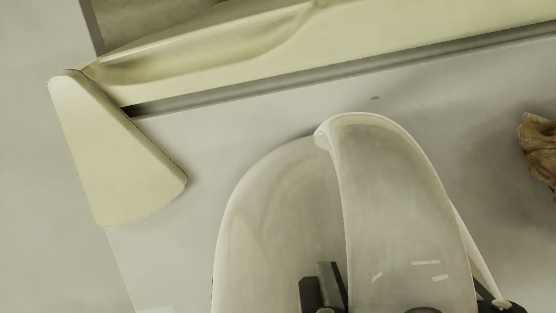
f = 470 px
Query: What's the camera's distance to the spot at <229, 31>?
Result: 34 cm
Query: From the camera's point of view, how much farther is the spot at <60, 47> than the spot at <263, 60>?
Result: 13 cm
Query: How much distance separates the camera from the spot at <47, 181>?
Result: 49 cm
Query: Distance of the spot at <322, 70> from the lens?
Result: 32 cm
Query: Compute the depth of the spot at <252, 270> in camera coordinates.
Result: 21 cm
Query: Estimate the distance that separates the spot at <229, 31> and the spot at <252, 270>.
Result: 19 cm
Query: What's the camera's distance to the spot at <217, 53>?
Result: 34 cm
